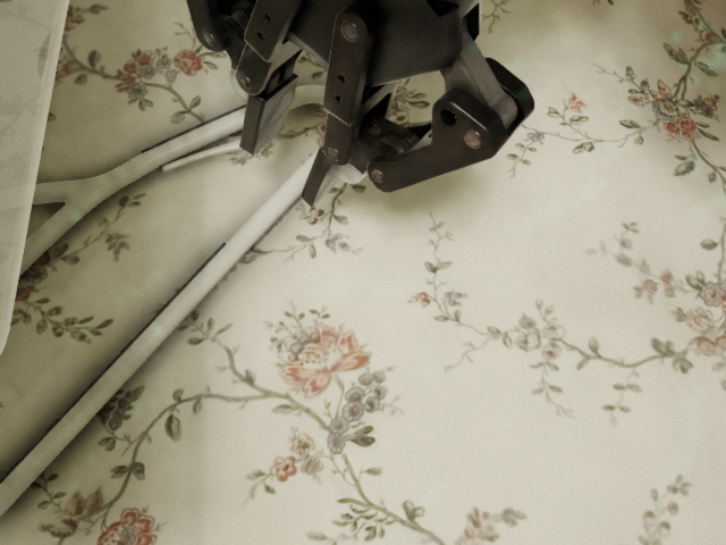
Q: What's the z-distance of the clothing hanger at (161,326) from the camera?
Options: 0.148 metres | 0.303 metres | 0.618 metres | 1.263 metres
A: 0.303 metres
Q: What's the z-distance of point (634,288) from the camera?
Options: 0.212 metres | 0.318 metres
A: 0.318 metres
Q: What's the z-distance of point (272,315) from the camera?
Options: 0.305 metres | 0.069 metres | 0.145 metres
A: 0.305 metres
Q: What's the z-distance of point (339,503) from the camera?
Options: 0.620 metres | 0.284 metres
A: 0.284 metres
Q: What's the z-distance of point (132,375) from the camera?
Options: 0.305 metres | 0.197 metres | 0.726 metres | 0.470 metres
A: 0.305 metres
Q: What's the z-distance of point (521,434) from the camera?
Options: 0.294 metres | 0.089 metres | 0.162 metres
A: 0.294 metres
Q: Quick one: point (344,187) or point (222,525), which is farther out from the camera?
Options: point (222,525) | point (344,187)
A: point (344,187)
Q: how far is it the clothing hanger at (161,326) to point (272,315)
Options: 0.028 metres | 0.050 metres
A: 0.050 metres
